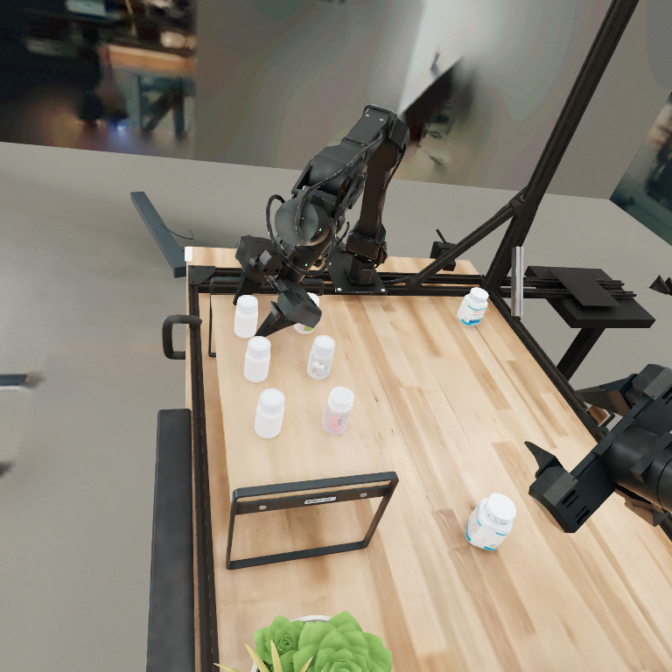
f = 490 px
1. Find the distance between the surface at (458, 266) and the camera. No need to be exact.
138 cm.
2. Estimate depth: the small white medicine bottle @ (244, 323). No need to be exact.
74 cm.
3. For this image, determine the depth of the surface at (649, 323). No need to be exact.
137 cm.
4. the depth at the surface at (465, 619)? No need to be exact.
65 cm.
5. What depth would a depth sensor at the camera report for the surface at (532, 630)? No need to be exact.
66 cm.
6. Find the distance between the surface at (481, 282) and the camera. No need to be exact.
131 cm.
